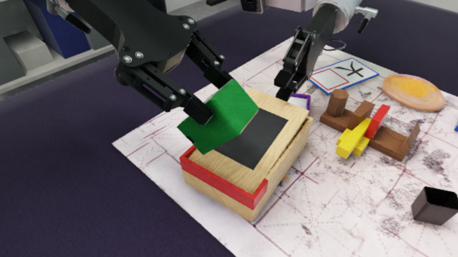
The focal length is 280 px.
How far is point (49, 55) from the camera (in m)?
1.689
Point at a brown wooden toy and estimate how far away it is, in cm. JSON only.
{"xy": [334, 108], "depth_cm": 43.7}
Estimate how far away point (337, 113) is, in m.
0.441
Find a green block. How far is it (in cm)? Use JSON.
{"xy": [235, 105], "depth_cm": 23.8}
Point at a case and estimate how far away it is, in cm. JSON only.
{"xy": [212, 181], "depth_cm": 32.3}
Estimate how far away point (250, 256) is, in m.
0.309
